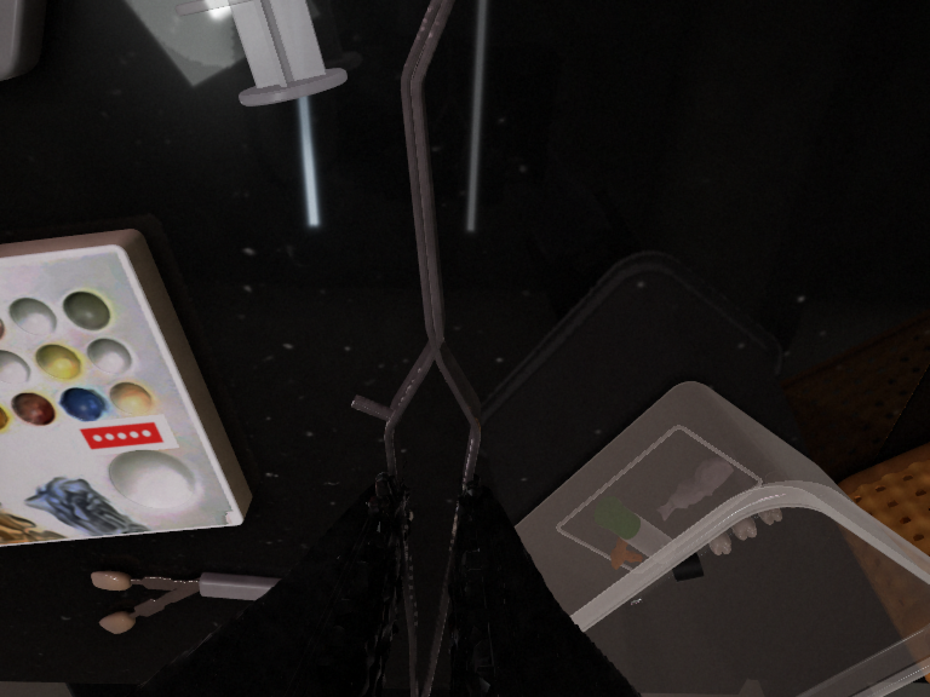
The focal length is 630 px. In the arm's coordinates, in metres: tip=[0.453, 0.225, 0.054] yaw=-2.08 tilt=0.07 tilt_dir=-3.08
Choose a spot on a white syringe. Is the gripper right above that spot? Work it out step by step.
White syringe: at (274, 39)
Spot straight below the gripper: (443, 287)
Error right in the image ~ -0.033 m
Error up in the image ~ 0.057 m
Image right, in the arm's axes = (cos(yaw), sin(yaw)) = (cos(-2.08), sin(-2.08)) = (-0.487, -0.873)
Image up, in the arm's axes = (-sin(yaw), cos(yaw)) = (0.873, -0.487)
Move = error right * image right + error up * image up = -0.033 * (-0.487, -0.873) + 0.057 * (0.873, -0.487) = (0.066, 0.001) m
Target = tip + move = (0.453, 0.225) + (0.066, 0.001) = (0.519, 0.226) m
Distance to move = sqrt(0.066**2 + 0.001**2) = 0.066 m
Lined up (within 0.02 m)? 0.066 >= 0.02, so no
